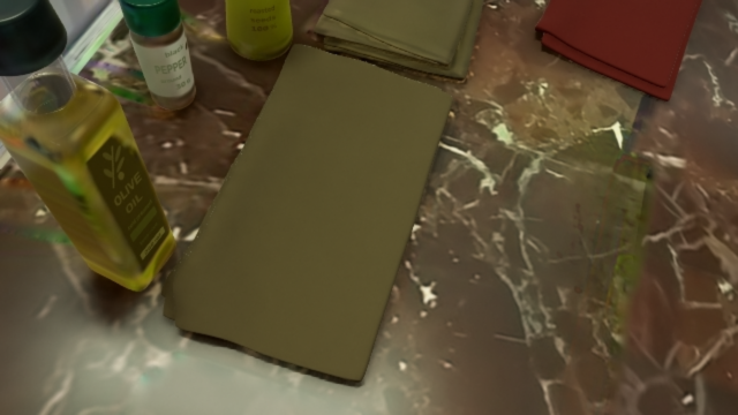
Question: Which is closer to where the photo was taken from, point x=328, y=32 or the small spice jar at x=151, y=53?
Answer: The small spice jar at x=151, y=53

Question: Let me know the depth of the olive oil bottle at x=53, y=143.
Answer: Roughly 24.2 centimeters

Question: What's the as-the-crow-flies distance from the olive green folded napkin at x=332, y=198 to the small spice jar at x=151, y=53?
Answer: Roughly 15.5 centimeters

